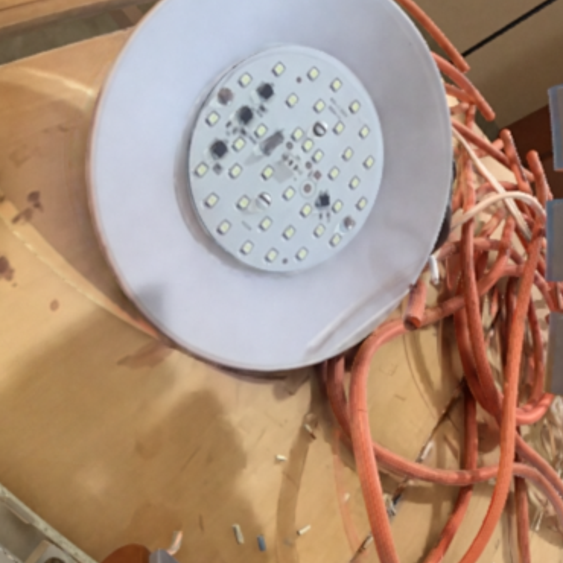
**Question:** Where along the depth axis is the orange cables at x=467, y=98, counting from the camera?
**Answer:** The orange cables at x=467, y=98 sits about 15.5 inches away.

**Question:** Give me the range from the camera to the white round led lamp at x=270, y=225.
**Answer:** It's 8.6 inches away.

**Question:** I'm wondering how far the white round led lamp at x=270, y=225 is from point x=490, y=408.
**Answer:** 6.6 inches

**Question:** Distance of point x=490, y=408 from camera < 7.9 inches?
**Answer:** No

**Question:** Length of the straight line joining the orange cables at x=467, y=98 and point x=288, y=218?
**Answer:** Roughly 9.4 inches.

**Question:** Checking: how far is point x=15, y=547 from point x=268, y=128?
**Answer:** Just about 6.3 inches.

